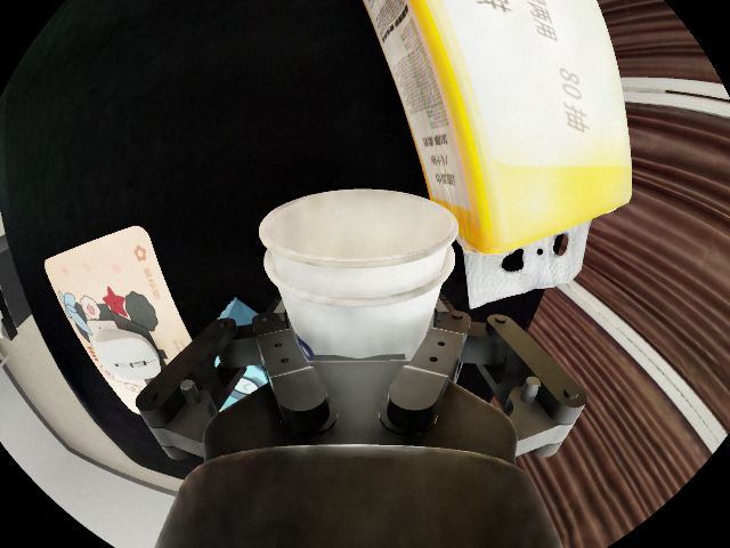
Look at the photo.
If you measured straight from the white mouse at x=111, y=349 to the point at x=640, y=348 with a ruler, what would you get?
approx. 867mm
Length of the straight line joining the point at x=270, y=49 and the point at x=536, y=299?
approx. 330mm
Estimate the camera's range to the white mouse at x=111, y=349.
approx. 203mm
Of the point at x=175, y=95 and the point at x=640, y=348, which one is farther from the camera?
the point at x=640, y=348
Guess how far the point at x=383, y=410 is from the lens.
approx. 65mm
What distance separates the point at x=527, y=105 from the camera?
approx. 99mm
